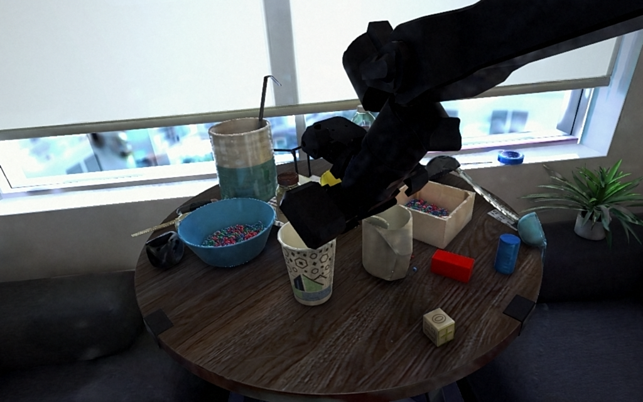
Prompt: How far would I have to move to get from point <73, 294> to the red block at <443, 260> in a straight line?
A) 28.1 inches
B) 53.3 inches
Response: B)

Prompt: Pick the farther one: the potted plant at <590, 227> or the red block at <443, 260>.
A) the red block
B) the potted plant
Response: B)

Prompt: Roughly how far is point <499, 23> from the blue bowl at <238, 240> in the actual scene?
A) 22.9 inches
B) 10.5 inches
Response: A)

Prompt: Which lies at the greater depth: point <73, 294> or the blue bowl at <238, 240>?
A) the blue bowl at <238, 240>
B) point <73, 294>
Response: B)

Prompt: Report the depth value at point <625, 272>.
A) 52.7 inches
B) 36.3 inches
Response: A)

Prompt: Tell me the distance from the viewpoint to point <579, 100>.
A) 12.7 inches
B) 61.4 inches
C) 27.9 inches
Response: B)

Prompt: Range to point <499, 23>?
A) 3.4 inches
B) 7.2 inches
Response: B)

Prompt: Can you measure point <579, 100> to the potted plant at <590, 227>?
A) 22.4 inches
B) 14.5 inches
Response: A)

